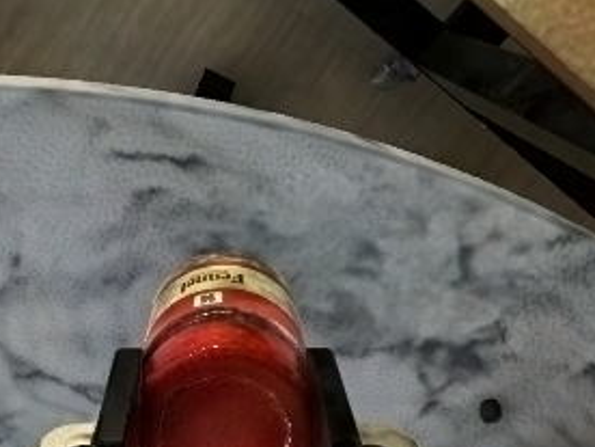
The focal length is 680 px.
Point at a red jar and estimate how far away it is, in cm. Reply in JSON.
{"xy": [255, 288], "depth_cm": 18.3}
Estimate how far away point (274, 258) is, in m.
0.245
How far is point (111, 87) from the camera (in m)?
0.239
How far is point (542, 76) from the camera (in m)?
0.589
